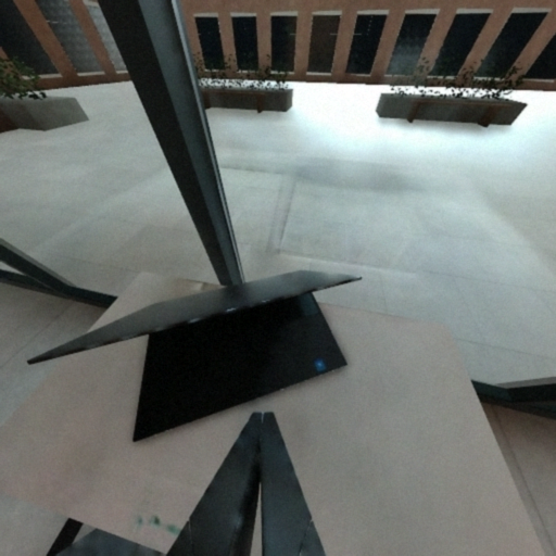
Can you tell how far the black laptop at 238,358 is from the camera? 335 mm
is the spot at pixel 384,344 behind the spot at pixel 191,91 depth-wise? Yes
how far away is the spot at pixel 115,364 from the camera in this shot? 343 mm
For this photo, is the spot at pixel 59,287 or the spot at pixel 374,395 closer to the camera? The spot at pixel 374,395
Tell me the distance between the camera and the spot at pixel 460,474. 257 mm
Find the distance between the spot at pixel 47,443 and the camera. 272 mm
